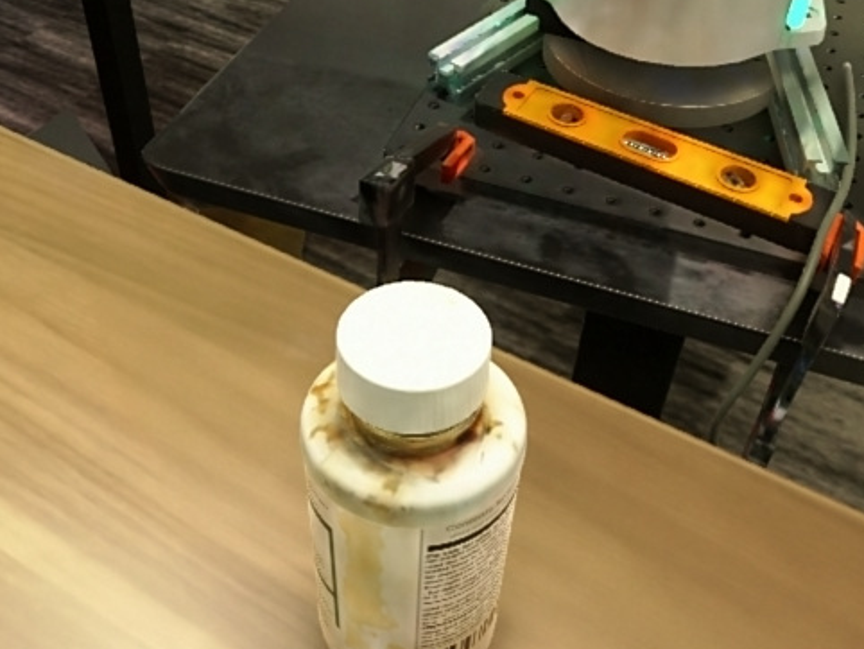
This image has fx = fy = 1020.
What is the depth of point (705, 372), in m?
1.760
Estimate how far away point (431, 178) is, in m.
0.606
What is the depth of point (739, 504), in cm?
26.6
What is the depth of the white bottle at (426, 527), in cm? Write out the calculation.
Real span ≈ 3.8 cm
Endpoints: (311, 529), (510, 527)
Apparent span = √((510 − 311)² + (529 − 527)²) = 199 px
Depth = focal length × real span / apparent span = 1020 × 3.8 / 199 = 19.5 cm
